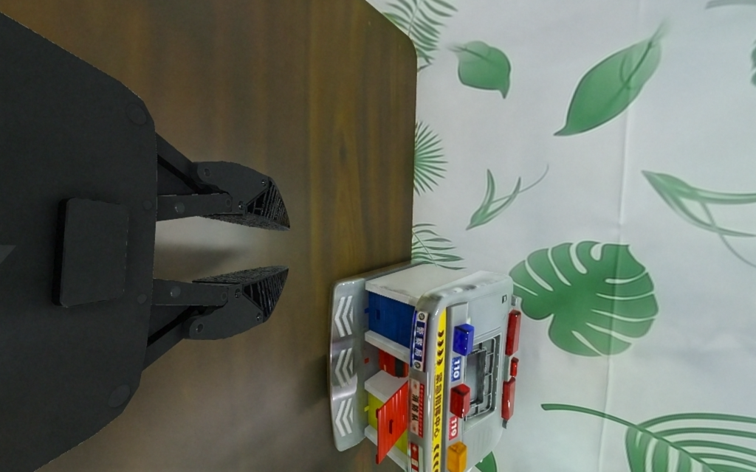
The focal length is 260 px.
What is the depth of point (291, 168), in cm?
26.6
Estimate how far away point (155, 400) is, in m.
0.201
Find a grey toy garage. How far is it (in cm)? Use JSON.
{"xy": [460, 338], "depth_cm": 26.3}
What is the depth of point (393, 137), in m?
0.380
